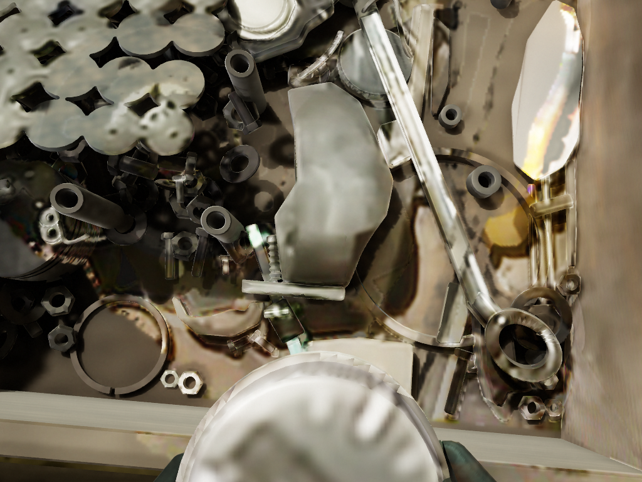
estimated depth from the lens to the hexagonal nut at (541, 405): 0.290 meters
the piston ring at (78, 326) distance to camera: 0.299 meters
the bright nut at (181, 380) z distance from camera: 0.293 meters
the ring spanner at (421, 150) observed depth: 0.291 meters
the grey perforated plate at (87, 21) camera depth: 0.272 meters
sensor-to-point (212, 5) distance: 0.282 meters
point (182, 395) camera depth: 0.297 meters
